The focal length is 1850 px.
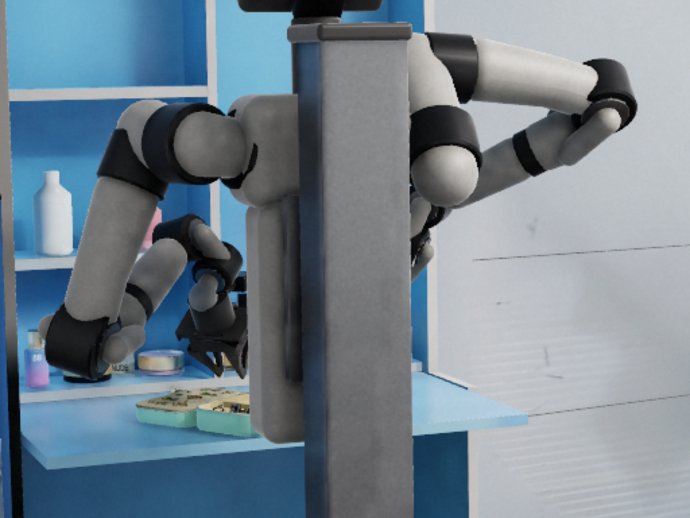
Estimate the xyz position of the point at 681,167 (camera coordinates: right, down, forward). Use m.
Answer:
(0.603, -0.163, 3.310)

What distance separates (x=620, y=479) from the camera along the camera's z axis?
10.918ft

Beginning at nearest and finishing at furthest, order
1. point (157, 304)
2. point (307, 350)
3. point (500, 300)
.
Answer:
point (307, 350)
point (157, 304)
point (500, 300)

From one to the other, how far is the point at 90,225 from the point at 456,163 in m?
0.444

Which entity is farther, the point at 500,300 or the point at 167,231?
the point at 500,300

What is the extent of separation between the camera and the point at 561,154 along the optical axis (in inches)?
95.54

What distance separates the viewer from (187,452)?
8.018ft

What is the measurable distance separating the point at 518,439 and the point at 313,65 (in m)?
1.360

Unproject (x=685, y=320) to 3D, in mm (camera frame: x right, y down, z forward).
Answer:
(616, 111, 3343)

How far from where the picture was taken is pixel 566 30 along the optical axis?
3204 millimetres

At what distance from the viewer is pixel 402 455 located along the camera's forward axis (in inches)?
82.17

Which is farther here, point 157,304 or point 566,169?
point 566,169

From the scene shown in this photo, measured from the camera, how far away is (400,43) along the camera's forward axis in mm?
2039

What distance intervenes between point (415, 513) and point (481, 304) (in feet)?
1.294

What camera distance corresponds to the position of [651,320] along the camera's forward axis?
3319mm

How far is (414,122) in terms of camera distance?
7.270 feet

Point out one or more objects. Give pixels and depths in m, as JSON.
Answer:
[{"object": "white bottle", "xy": [53, 236], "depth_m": 2.761}, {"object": "round cosmetic container", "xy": [151, 358], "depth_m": 2.864}]

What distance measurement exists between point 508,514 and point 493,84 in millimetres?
1159
